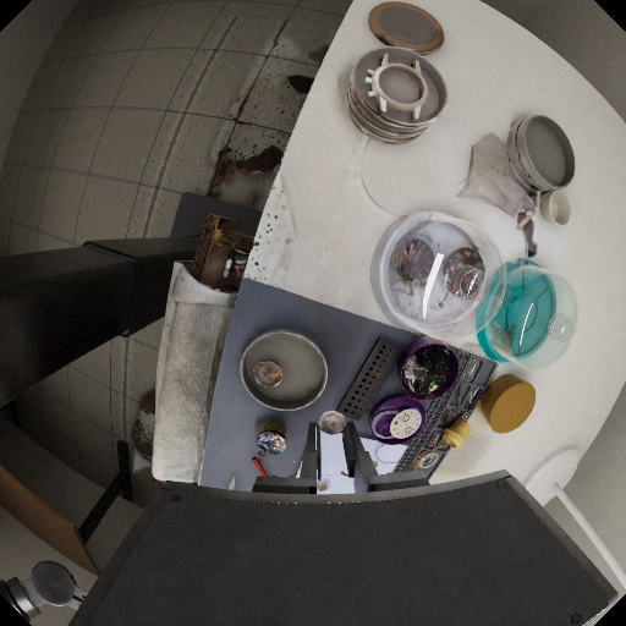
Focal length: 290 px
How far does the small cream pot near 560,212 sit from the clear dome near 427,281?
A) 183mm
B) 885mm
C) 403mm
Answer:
A
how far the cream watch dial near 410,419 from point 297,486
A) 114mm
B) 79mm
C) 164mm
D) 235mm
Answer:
C
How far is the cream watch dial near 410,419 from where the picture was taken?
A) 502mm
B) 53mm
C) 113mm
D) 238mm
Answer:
D
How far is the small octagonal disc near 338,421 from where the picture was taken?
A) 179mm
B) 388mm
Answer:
A
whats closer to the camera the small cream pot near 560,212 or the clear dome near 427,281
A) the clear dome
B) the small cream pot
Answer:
A
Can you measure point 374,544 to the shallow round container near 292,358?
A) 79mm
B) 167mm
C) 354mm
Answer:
B
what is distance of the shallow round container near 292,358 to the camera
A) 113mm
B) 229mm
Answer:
B
